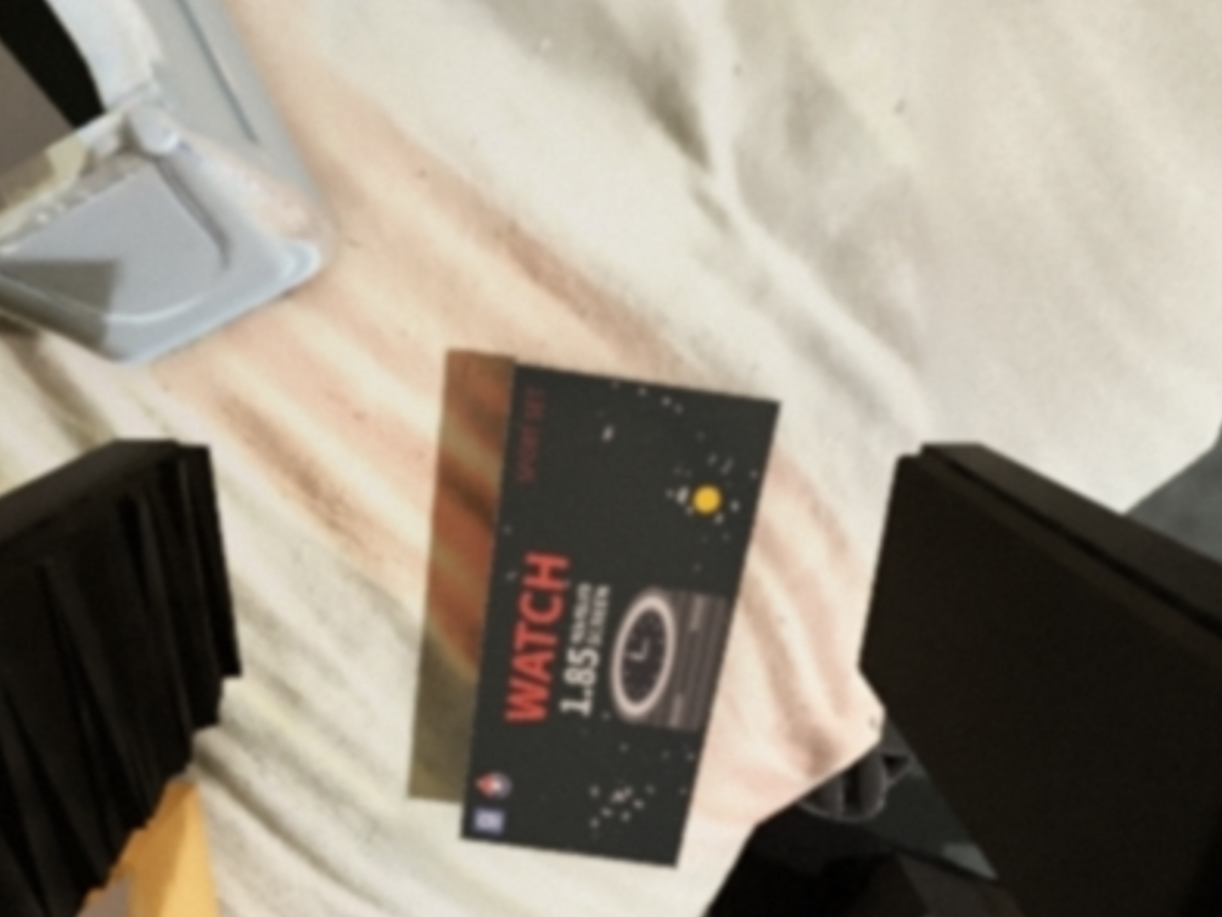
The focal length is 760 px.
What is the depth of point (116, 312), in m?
0.257
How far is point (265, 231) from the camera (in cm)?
24.7
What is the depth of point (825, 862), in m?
0.705
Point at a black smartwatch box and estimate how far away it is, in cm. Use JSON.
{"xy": [586, 470], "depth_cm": 27.3}
